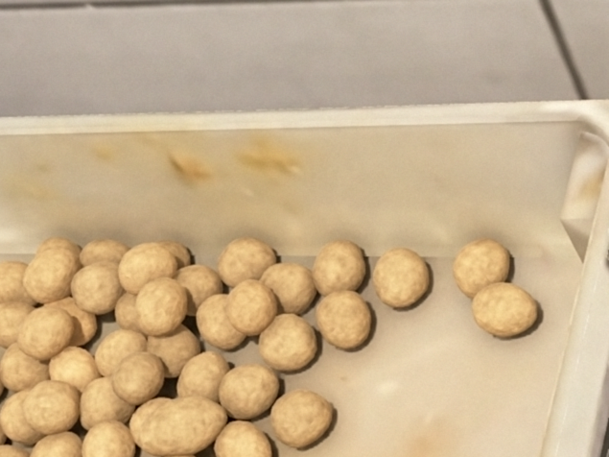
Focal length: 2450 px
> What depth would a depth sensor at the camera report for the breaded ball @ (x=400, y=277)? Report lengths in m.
1.21 meters
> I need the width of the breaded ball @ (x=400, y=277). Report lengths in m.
0.03 meters
